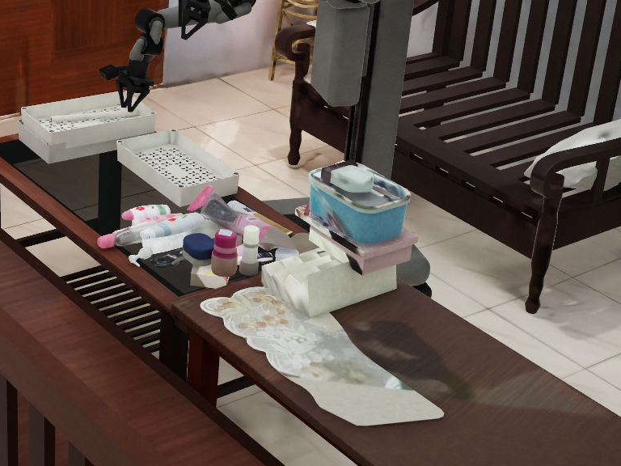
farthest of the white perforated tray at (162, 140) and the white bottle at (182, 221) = white perforated tray
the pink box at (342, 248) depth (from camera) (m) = 3.1
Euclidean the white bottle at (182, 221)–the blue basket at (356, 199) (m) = 0.5
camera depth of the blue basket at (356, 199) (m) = 3.1
